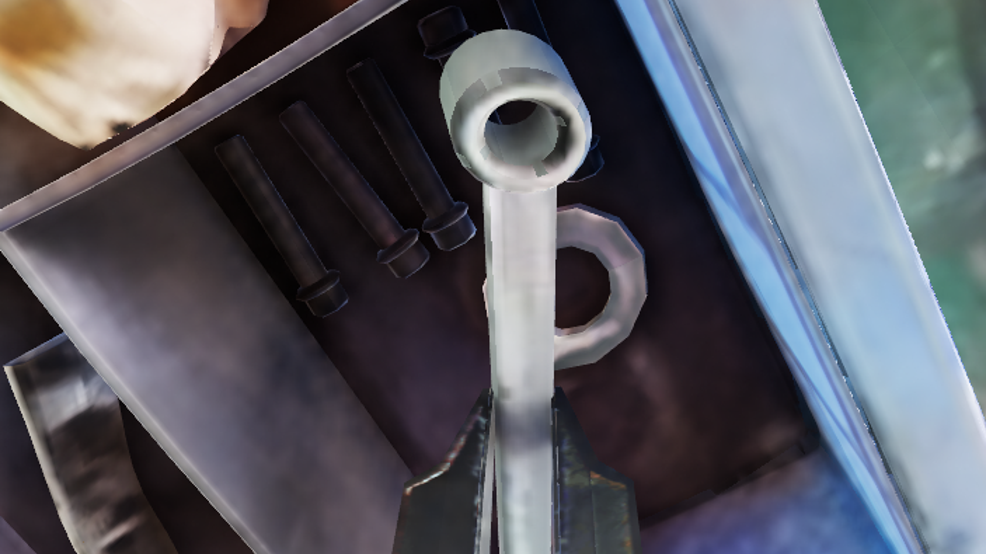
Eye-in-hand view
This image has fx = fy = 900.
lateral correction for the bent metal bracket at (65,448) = left
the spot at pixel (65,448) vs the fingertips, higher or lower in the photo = lower
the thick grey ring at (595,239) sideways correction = right by 16 millimeters
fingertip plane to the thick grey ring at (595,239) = 48 millimeters
